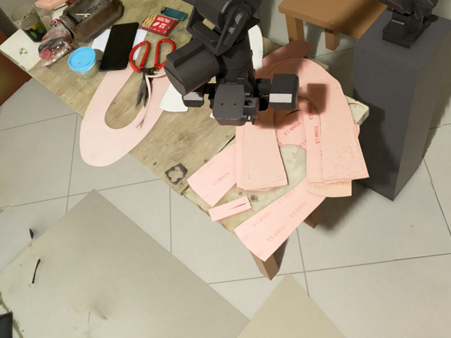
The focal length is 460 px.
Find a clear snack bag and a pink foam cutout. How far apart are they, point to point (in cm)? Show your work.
Clear snack bag: at (49, 52), depth ≈ 121.2 cm
Pink foam cutout: at (288, 50), depth ≈ 101.0 cm
Gap across the image ≈ 58.2 cm
Depth gap = 121.2 − 101.0 = 20.2 cm
Straight-line distance = √(gap across the image² + depth gap²) = √(58.2² + 20.2²) = 61.6 cm
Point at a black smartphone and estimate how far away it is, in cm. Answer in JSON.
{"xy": [115, 54], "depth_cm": 117.3}
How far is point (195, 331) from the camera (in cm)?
136.8
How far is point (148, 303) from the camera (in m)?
1.457
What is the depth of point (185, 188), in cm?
91.9
